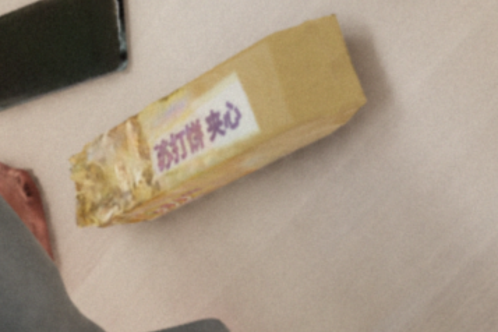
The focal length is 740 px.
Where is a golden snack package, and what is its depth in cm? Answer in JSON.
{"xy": [290, 92], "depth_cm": 42.1}
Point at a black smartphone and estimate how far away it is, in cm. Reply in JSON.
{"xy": [67, 46], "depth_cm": 56.9}
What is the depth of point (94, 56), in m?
0.554
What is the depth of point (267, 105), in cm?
42.8
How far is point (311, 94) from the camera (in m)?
0.421
